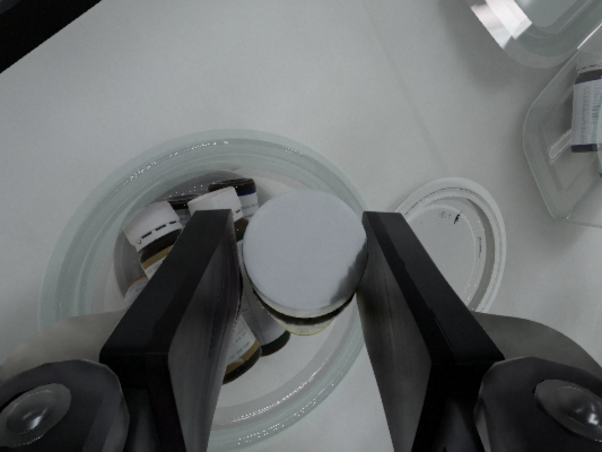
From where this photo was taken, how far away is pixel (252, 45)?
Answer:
I'd say 17.8cm.
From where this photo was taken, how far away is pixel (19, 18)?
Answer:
I'd say 21.7cm.
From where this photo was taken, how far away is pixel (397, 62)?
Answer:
I'd say 21.7cm.
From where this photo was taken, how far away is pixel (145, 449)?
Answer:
I'd say 3.0cm.
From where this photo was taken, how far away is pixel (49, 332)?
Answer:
I'd say 3.9cm.
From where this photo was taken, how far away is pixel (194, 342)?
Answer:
I'd say 4.1cm.
